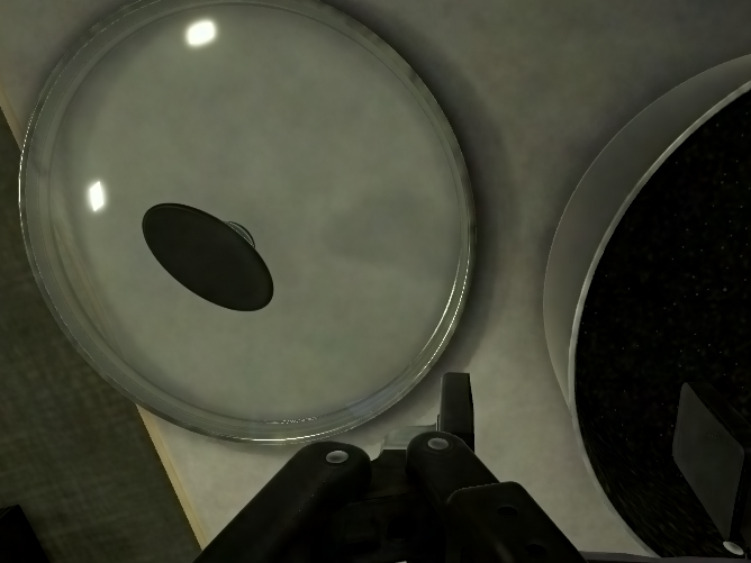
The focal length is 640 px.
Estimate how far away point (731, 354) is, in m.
0.34
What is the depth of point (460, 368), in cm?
35.7
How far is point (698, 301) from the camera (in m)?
0.33
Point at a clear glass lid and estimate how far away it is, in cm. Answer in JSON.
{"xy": [259, 176], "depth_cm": 29.7}
